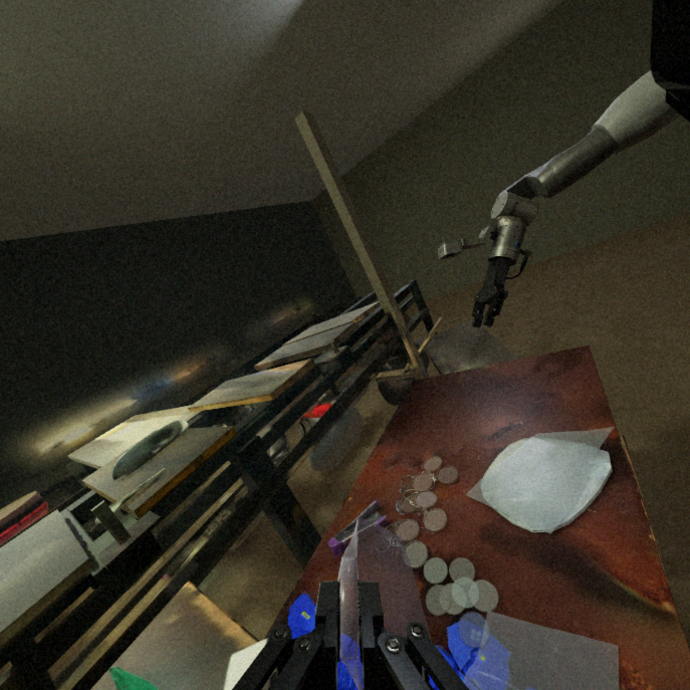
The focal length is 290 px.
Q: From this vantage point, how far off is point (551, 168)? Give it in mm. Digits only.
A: 566
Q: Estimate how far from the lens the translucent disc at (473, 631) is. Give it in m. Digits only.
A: 0.345
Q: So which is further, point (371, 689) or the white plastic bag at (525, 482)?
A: white plastic bag at (525, 482)
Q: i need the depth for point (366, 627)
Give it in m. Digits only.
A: 0.102
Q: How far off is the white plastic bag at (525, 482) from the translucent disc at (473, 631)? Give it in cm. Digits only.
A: 23.0
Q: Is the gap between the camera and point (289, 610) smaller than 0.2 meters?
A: No
